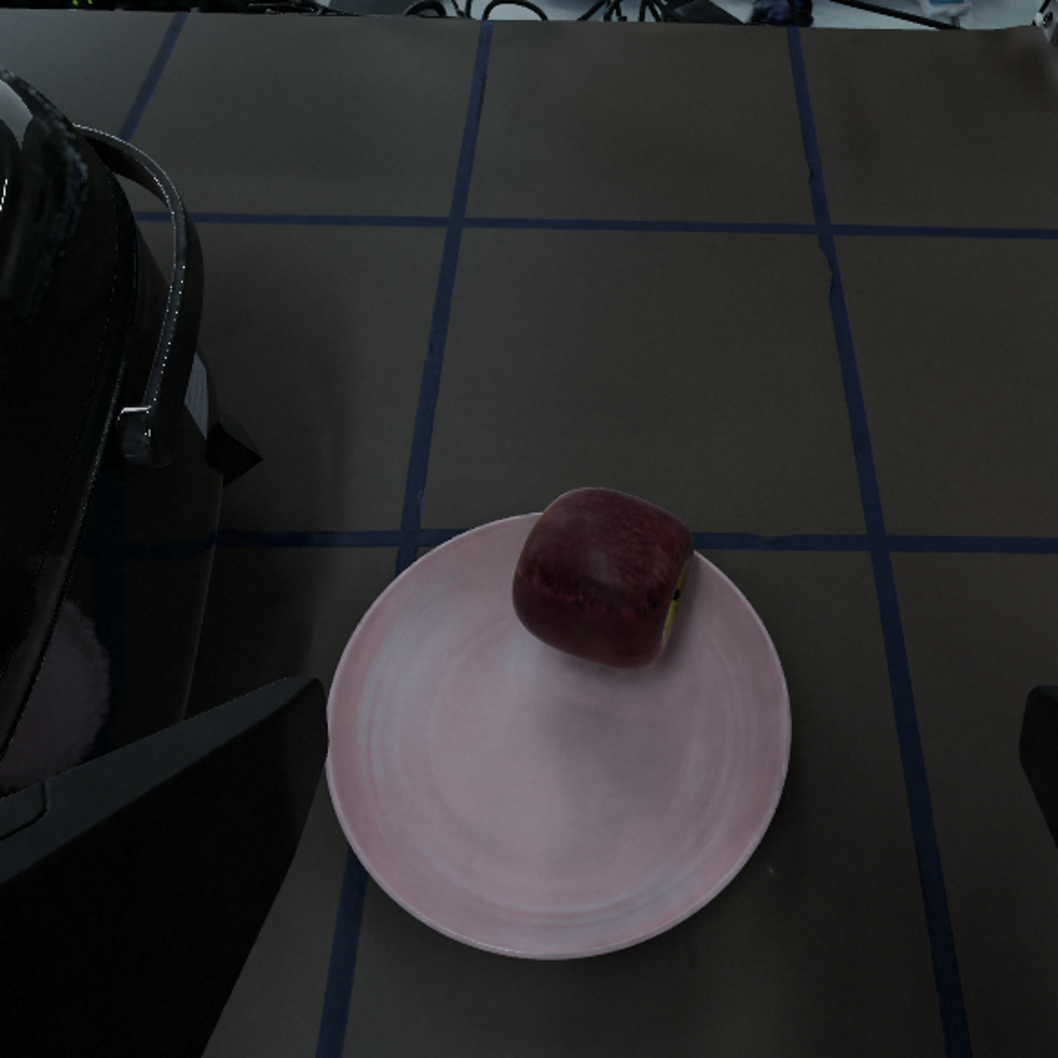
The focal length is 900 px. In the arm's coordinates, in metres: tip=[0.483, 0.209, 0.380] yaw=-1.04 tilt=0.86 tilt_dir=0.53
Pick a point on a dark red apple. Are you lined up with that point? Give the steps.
Dark red apple: pixel (624, 607)
Where the gripper would land, going straight down: (623, 972)
Error right in the image ~ -0.002 m
Error up in the image ~ 0.124 m
Image right, in the arm's axes = (cos(yaw), sin(yaw)) = (cos(-1.04), sin(-1.04)) = (0.506, -0.862)
Image up, in the arm's axes = (-sin(yaw), cos(yaw)) = (0.862, 0.506)
Move = error right * image right + error up * image up = -0.002 * (0.506, -0.862) + 0.124 * (0.862, 0.506) = (0.106, 0.064) m
Target = tip + move = (0.483, 0.209) + (0.106, 0.064) = (0.589, 0.273) m
Distance to move = sqrt(0.106**2 + 0.064**2) = 0.124 m
Lined up (within 0.02 m)? 0.124 >= 0.02, so no
